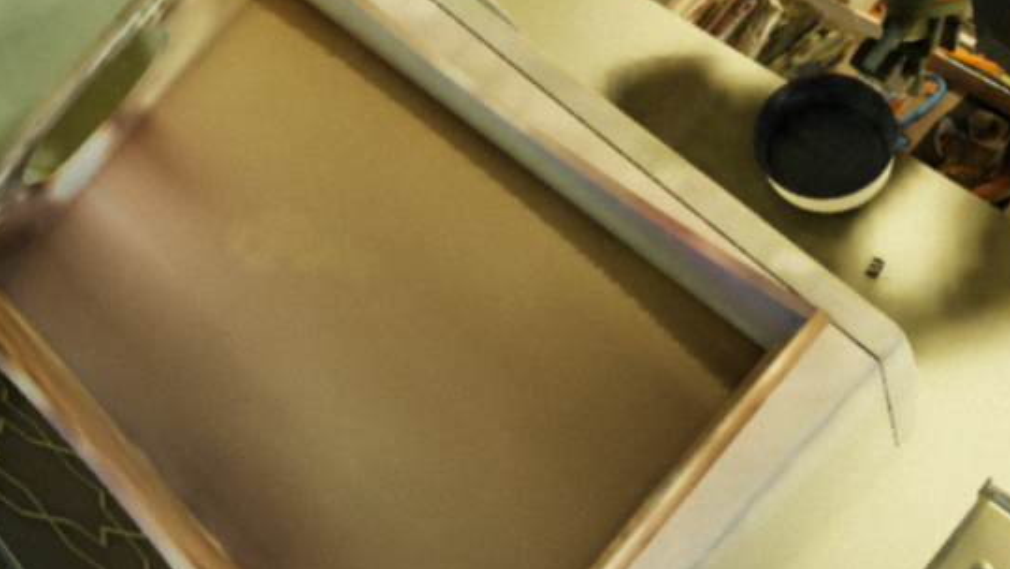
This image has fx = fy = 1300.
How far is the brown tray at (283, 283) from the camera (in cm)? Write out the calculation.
Real size ≈ 34.6 cm
Edge pixels: (157, 548), (516, 112)
Size in pixels = √((516 − 157)² + (548 − 112)²) = 565 px
Distance = focal length × real size ÷ size in pixels = 1300 × 34.6 ÷ 565 = 79.6 cm
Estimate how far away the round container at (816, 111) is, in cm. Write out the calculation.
Real size ≈ 11.1 cm
Edge pixels: (761, 108), (890, 173)
Size in pixels = √((890 − 761)² + (173 − 108)²) = 144 px
Distance = focal length × real size ÷ size in pixels = 1300 × 11.1 ÷ 144 = 100.2 cm
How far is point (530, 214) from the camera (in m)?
0.819
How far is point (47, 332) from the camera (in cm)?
92.3
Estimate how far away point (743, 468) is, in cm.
72.0
